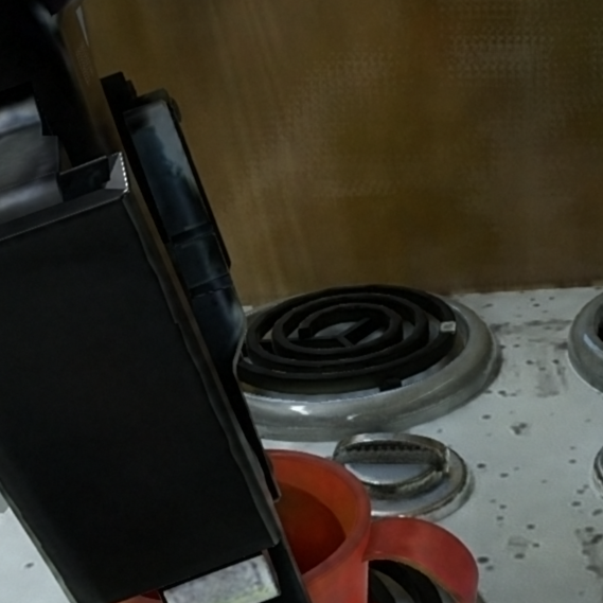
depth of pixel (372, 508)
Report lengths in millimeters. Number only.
355
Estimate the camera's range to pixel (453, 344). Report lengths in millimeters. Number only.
450
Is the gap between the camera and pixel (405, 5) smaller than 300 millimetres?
No.
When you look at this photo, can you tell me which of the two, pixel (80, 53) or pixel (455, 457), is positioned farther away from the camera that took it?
pixel (455, 457)
